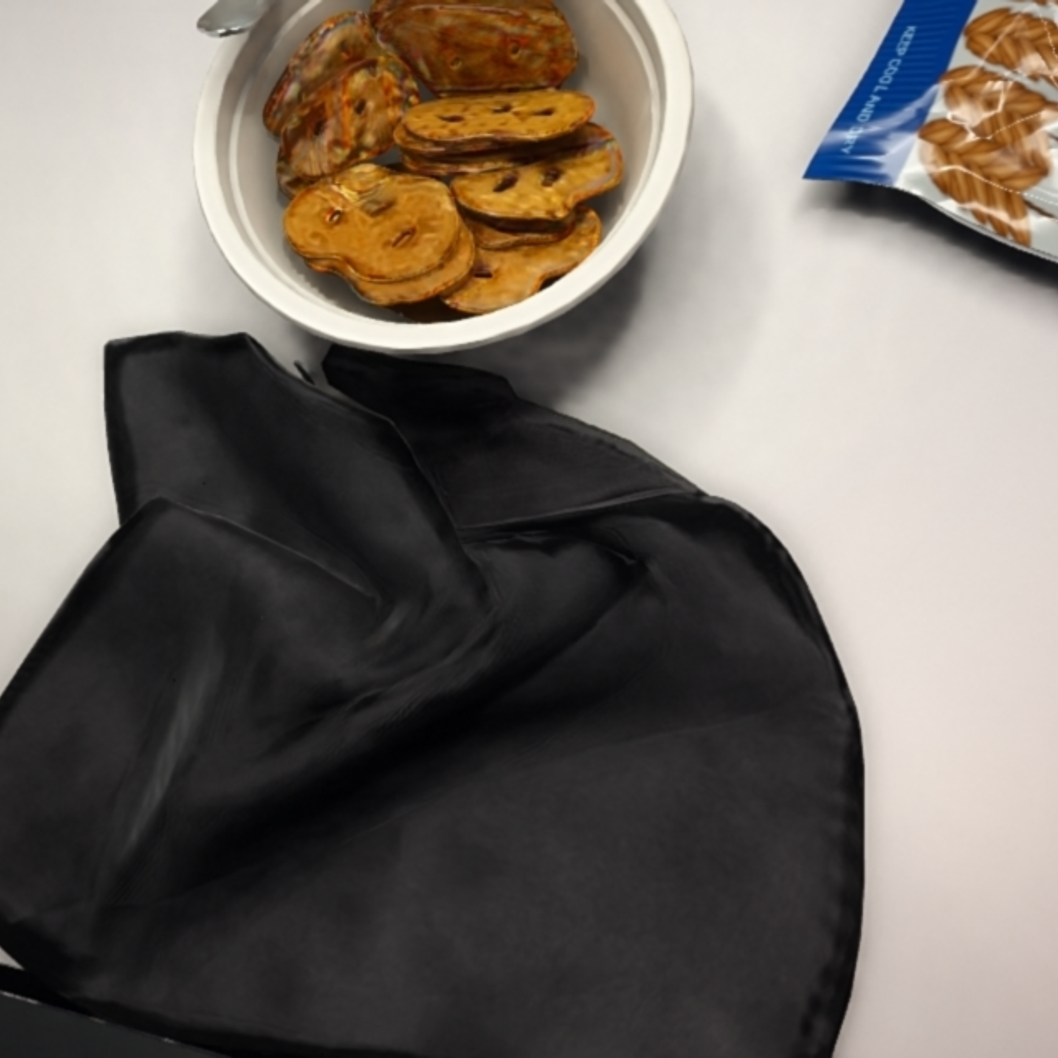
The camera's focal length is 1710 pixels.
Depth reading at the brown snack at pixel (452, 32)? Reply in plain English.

It's roughly 21.8 in from the lens.

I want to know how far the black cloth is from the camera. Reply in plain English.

Somewhere near 21.2 in.

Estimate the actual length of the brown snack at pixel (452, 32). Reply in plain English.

2.5 in, roughly.

